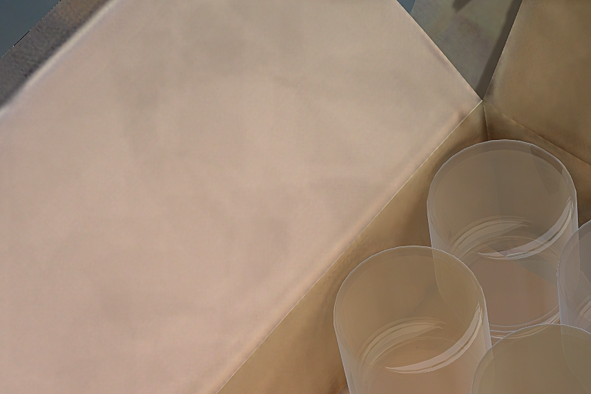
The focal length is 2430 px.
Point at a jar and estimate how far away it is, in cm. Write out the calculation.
Position in the image: (398, 301)
Endpoints: (343, 364), (489, 330)
Size in pixels = √((489 − 343)² + (364 − 330)²) = 150 px
Real size ≈ 5.9 cm
Distance from the camera = focal length × real size ÷ size in pixels = 2430 × 5.9 ÷ 150 = 95.6 cm
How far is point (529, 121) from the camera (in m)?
0.977
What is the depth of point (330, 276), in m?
0.955
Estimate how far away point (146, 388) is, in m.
0.916
